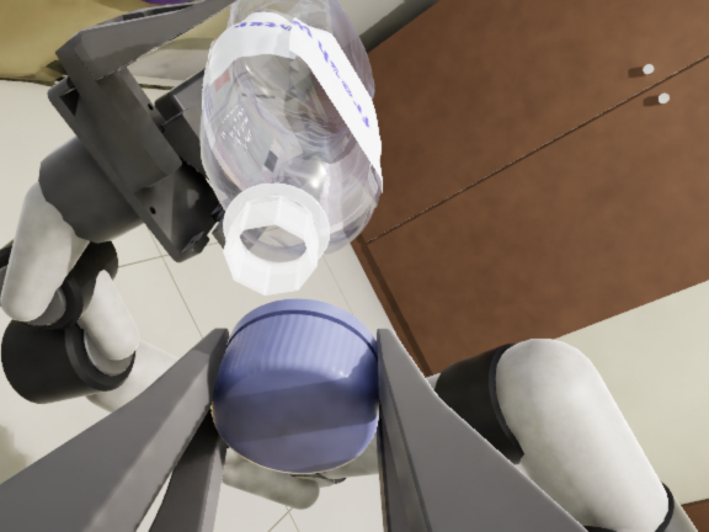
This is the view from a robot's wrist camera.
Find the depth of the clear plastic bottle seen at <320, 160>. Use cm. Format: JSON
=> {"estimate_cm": 19.4}
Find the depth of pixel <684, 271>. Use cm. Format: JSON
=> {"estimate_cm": 158.4}
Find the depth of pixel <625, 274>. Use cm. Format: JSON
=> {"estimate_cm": 164.6}
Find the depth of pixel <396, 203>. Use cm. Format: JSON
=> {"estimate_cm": 189.4}
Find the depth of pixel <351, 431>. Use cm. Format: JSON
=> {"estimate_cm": 11.5}
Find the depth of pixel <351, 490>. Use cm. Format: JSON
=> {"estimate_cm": 149.2}
